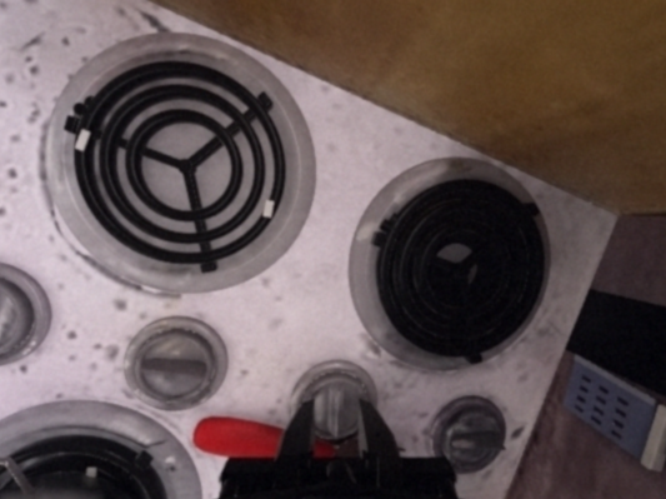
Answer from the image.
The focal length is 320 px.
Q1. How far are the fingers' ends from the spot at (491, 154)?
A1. approx. 18.3 cm

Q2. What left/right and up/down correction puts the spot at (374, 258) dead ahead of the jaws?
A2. right: 2.2 cm; up: 9.3 cm

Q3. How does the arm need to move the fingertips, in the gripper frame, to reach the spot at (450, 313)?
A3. right: 6.8 cm; up: 6.0 cm; forward: 0.8 cm

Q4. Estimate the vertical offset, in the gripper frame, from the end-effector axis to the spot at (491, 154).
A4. up: 15.6 cm

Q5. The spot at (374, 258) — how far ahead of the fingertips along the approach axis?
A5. approx. 0.8 cm

